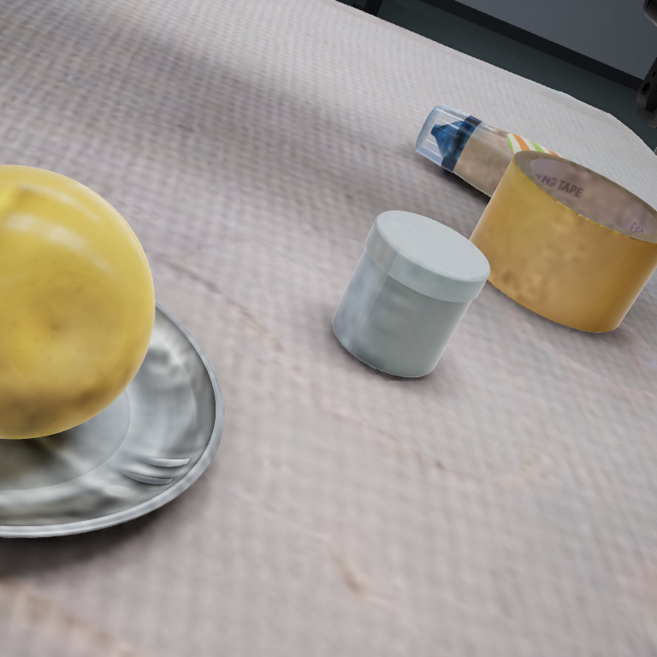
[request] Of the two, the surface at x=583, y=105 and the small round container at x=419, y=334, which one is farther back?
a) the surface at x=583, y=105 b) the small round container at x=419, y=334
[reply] a
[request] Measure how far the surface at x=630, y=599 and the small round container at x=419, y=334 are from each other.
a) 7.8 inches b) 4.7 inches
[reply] b
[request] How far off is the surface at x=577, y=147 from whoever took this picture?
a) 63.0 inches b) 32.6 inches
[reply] b
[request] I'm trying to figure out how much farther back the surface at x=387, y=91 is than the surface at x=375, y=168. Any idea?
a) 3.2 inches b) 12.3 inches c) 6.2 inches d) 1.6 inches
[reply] c
